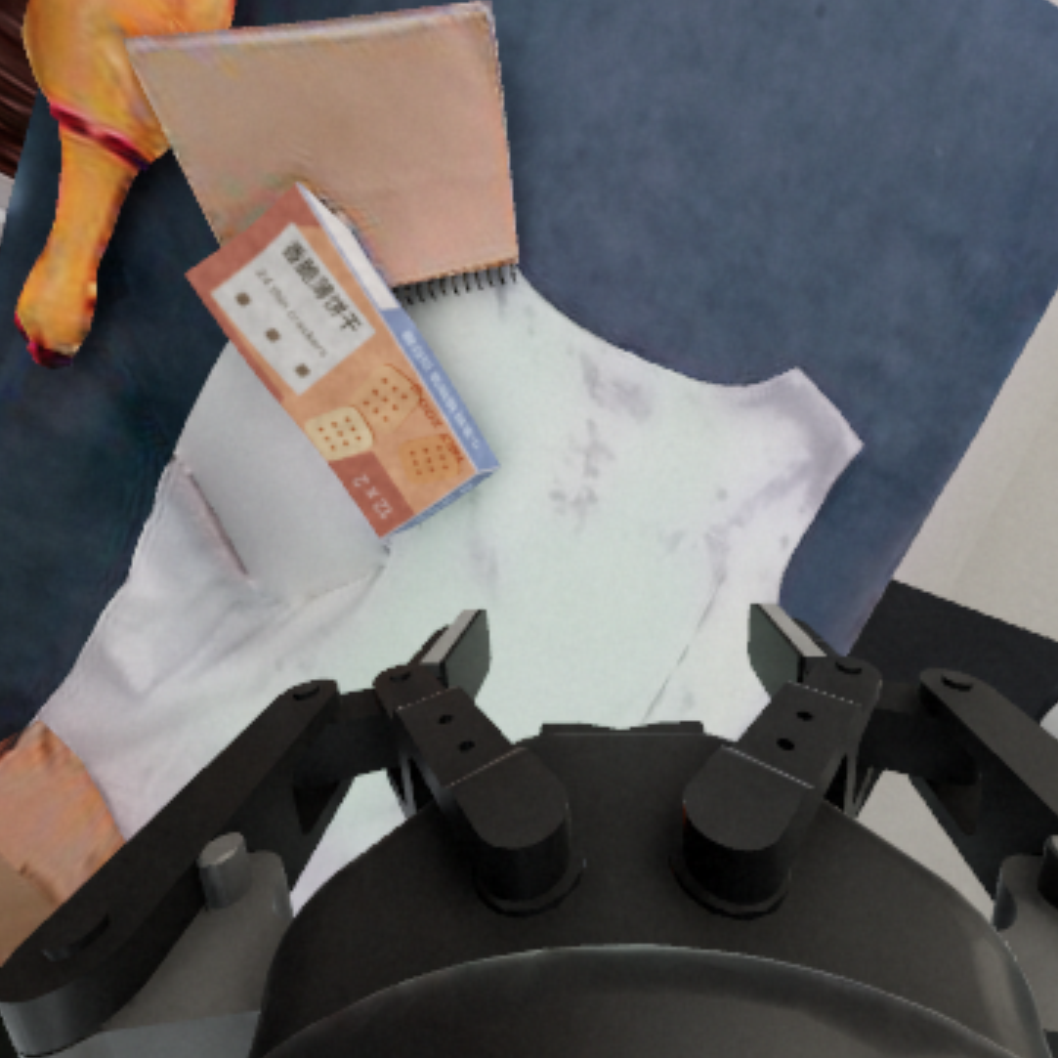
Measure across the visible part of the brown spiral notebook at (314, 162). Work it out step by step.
Physical size ~ 19.6 cm
Opposite edges: (187, 176), (506, 143)
Size in the image = sqrt((506 - 187)**2 + (176 - 143)**2) = 321 px
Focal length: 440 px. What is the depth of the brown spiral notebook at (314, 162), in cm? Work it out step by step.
Depth = focal length * physical size / size in the image = 440 * 19.6 / 321 = 26.9 cm
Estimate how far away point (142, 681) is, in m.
0.349
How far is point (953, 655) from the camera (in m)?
0.478
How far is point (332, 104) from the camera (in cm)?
26.3
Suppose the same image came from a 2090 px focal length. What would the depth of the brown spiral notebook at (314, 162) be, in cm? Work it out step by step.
Depth = focal length * physical size / size in the image = 2090 * 19.6 / 321 = 127.6 cm
